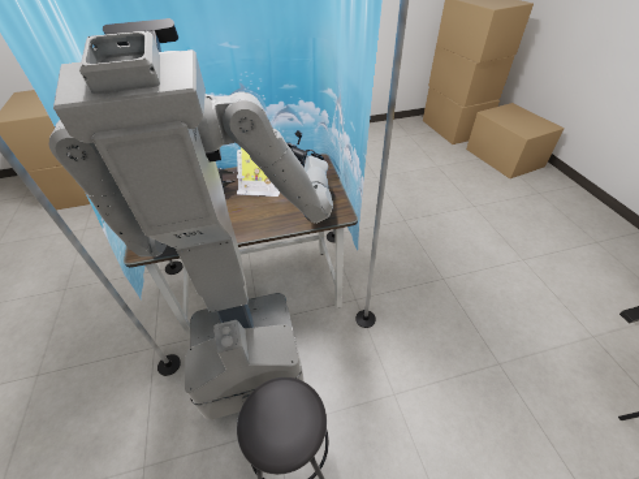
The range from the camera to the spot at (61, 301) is 2.2 m.
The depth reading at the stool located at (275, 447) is 1.2 m.
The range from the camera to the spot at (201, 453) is 1.6 m.
